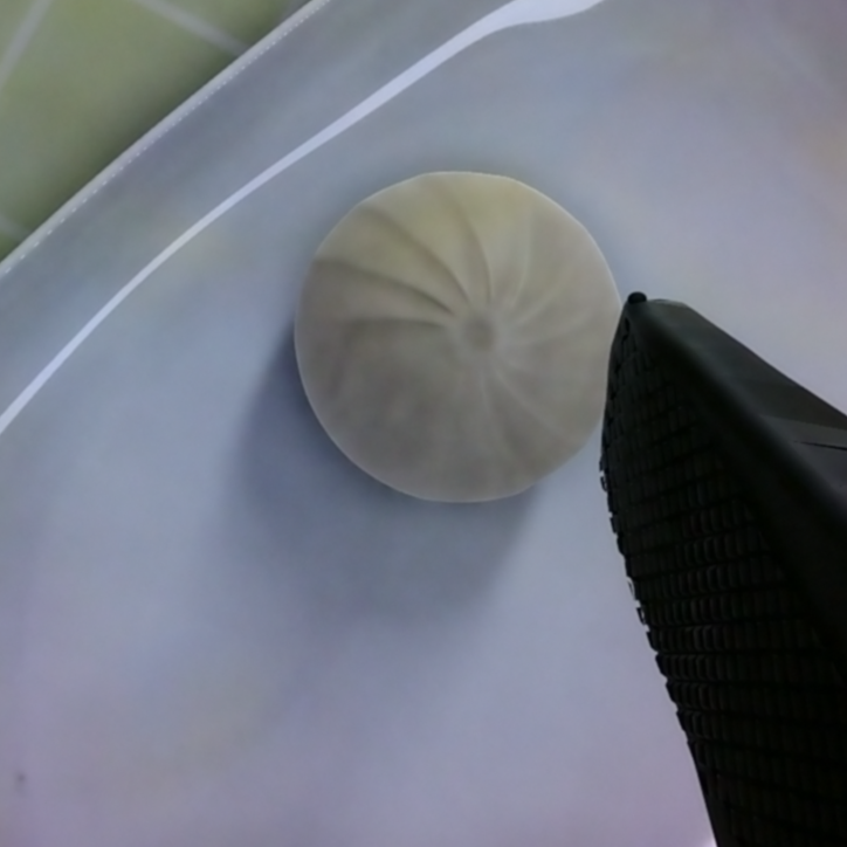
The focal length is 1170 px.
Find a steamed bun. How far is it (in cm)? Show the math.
Pixel: (488, 390)
Edges: (425, 499), (482, 174)
Size in pixels = √((482 − 425)² + (499 − 174)²) = 330 px
Actual size ≈ 5.0 cm
Depth = focal length × actual size ÷ size in pixels = 1170 × 5.0 ÷ 330 = 17.7 cm
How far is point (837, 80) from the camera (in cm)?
20.1
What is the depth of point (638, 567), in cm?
11.6
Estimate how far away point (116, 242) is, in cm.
19.4
